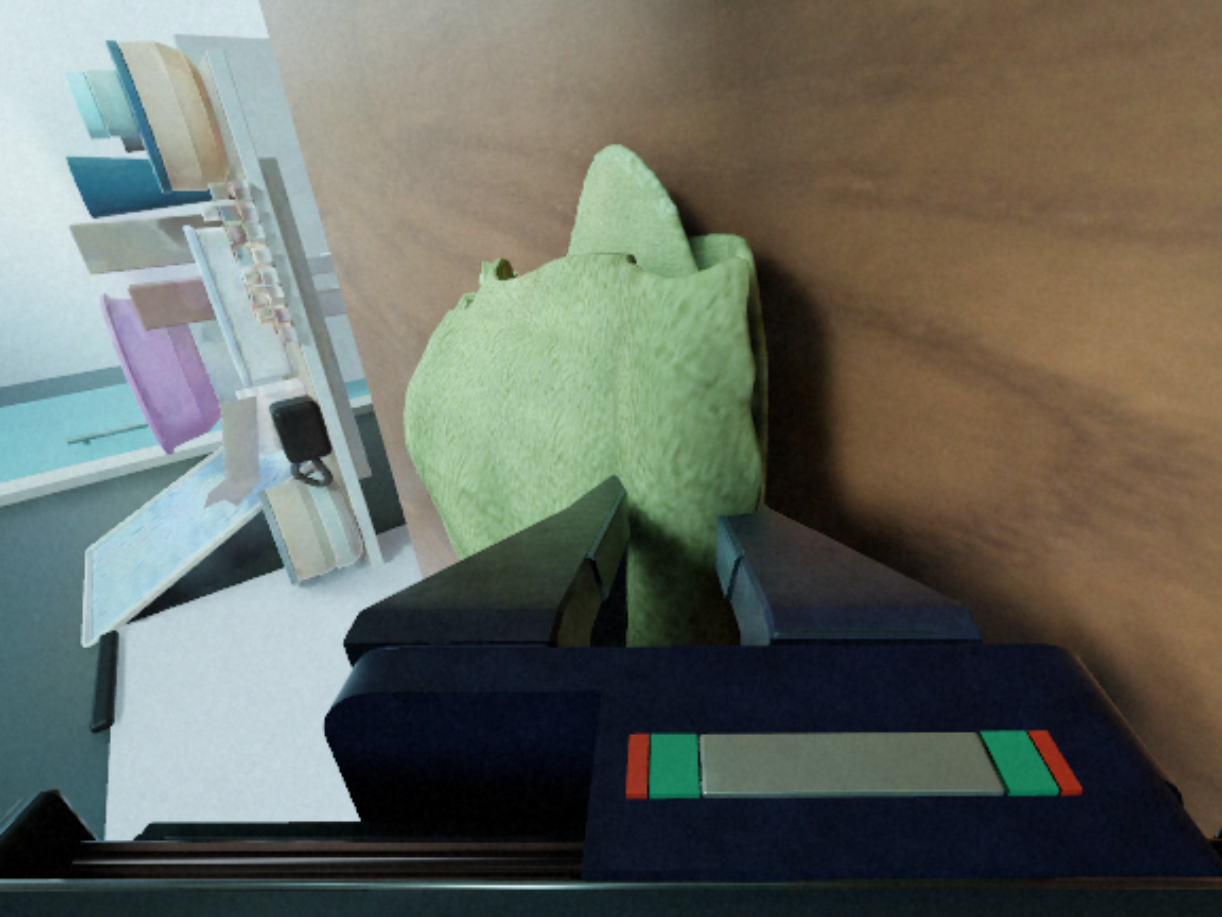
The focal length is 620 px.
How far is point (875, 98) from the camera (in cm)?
10.7
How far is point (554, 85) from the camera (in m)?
0.182
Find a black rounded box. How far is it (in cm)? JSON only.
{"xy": [302, 431], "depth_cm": 92.9}
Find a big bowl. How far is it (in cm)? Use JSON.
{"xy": [183, 136], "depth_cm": 81.0}
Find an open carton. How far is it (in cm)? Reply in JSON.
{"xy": [249, 410], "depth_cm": 97.0}
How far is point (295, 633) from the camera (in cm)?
92.9
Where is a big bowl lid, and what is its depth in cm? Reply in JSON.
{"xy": [111, 45], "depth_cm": 77.6}
